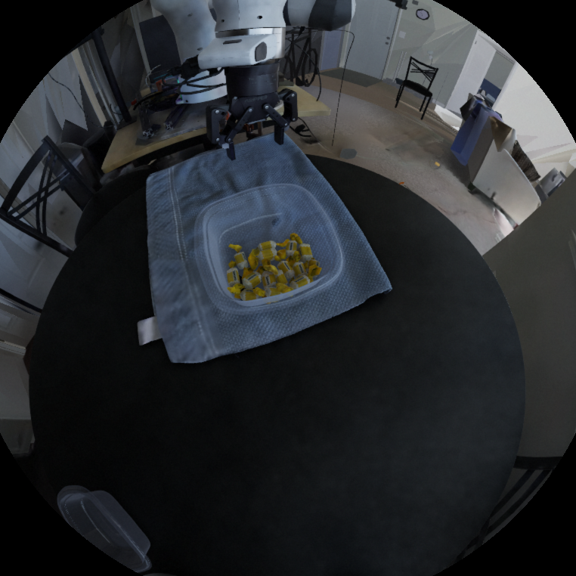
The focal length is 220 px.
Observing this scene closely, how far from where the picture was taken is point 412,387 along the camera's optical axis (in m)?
0.26

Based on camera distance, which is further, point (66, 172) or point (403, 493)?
point (66, 172)

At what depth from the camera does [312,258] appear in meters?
0.30

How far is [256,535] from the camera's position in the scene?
0.17 m

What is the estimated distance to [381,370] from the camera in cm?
26.4

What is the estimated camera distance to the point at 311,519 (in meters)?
0.18

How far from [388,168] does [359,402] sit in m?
1.85

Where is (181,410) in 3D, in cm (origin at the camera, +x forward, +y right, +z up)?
(23.5, -13.7, -15.8)

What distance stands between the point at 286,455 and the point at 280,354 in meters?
0.13

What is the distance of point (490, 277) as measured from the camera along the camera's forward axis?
1.078 ft

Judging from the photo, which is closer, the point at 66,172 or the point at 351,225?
the point at 351,225

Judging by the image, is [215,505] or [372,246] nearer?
[215,505]

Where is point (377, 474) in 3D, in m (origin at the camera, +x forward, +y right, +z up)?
(0.208, 0.121, -0.251)

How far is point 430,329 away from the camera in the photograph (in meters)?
0.29

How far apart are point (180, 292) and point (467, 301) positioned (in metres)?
0.47

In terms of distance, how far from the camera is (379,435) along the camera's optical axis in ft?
0.76

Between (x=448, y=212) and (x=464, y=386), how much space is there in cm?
169.6
